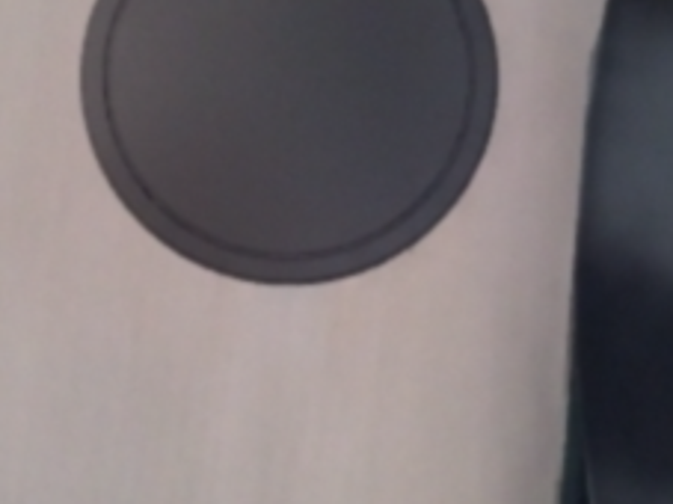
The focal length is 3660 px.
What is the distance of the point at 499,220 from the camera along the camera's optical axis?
43.5 centimetres

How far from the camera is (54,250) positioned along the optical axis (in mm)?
434

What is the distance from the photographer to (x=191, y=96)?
0.43m

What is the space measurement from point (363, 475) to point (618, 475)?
22.4 cm

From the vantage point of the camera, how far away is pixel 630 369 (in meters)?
0.21

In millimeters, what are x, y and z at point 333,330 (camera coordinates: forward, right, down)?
(433, 0, 9)

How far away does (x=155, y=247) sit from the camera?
43.4cm

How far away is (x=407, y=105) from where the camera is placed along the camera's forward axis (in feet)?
1.42

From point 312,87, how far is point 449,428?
0.142ft

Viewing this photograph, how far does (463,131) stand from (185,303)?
0.04 metres

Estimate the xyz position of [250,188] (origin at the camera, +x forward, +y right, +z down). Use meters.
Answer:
(0.433, -0.010, -0.008)

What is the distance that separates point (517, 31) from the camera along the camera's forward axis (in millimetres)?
437

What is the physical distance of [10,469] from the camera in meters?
0.43

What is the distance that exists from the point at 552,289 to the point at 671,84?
22.7 cm

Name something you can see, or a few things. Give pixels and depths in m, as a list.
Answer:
- cable grommet [348,42]: 0.435 m
